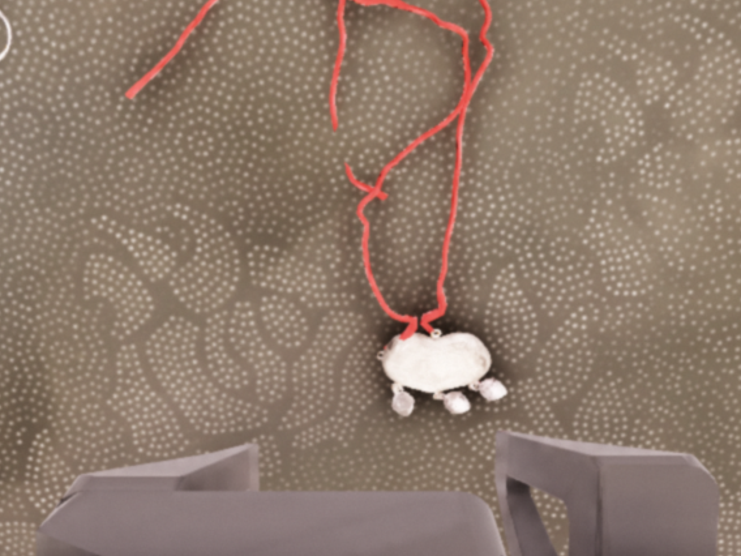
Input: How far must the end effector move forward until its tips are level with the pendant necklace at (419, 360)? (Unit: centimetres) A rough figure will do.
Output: 5 cm
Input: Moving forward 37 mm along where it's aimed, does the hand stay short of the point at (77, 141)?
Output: yes
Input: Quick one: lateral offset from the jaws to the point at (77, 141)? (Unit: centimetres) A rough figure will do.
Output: 9 cm left
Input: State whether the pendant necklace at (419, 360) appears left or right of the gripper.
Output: right
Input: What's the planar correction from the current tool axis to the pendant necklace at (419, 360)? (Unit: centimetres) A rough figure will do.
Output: 1 cm right and 1 cm up
